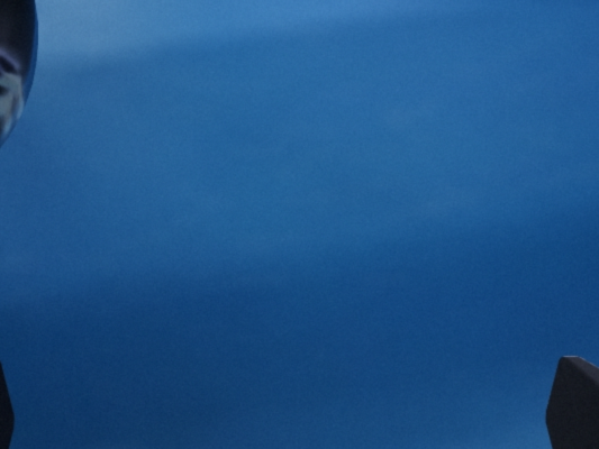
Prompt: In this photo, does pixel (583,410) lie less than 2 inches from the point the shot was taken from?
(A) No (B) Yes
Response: (A)

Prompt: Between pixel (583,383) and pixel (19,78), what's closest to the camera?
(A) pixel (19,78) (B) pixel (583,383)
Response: (B)

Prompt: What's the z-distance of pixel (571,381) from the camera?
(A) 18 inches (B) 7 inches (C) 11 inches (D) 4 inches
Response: (D)

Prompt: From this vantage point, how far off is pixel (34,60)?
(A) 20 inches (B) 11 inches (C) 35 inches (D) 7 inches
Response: (B)

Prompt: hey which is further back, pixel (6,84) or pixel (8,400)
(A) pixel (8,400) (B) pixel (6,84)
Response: (B)

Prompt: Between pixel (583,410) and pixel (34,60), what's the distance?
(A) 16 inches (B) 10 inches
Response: (B)

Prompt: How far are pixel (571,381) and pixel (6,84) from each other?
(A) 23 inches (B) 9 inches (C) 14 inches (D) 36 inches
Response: (B)

